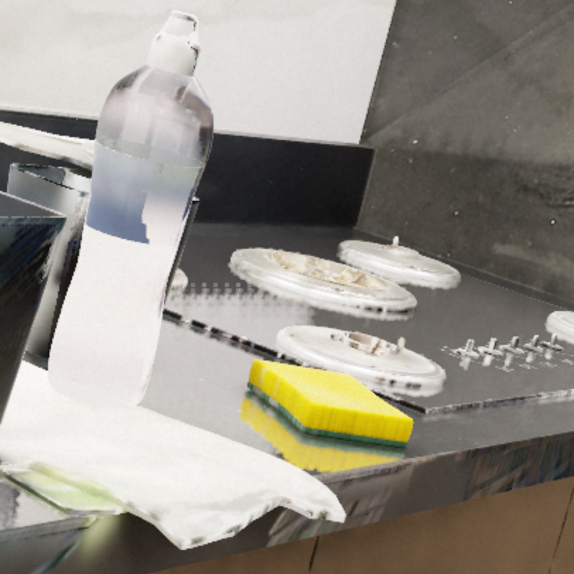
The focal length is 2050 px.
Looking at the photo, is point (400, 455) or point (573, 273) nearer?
point (400, 455)

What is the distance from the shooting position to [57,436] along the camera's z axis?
3.783ft

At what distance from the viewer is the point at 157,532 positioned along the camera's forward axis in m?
1.097

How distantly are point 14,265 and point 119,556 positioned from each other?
0.541 ft

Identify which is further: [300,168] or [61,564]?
[300,168]

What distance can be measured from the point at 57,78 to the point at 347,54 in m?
0.503

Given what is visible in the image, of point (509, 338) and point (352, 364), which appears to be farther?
point (509, 338)

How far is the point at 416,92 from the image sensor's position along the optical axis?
7.737 feet

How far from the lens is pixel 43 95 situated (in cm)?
189.6

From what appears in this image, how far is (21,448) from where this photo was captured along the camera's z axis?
110.7cm

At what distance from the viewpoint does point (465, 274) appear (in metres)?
2.258

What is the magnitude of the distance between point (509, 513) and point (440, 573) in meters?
0.108

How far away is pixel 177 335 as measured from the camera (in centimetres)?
153.7

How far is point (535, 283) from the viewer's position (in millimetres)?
2283

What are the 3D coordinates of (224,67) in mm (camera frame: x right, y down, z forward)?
(-65, -227, 2124)

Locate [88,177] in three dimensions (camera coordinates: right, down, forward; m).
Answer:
(-0.138, -0.076, 1.430)

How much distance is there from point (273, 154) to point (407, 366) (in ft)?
2.220
